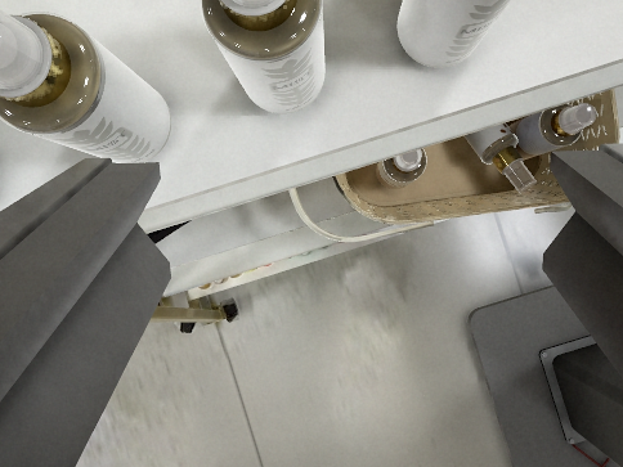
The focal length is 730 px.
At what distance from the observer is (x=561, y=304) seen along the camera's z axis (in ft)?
4.761

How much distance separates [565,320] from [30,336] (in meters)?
1.497

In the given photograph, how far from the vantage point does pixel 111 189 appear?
3.82 inches

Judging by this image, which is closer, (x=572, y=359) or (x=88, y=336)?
(x=88, y=336)

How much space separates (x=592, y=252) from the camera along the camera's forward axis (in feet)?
0.332

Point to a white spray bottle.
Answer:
(83,94)

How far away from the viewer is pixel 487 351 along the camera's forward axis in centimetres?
145.5

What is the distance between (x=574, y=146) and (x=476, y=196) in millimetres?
120

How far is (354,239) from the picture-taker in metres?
0.656

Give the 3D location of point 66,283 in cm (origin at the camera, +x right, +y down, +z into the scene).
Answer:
(-2.4, 0.5, 7.1)

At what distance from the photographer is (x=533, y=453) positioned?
1452 mm

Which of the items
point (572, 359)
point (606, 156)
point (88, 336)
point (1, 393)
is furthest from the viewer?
point (572, 359)

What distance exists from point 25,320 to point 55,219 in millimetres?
26

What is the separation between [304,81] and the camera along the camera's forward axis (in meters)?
0.304

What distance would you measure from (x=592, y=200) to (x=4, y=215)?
0.072 meters

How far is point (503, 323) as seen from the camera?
145.4 centimetres

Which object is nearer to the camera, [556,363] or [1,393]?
[1,393]

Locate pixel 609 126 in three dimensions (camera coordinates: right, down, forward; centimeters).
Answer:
(26.5, -9.5, 64.3)
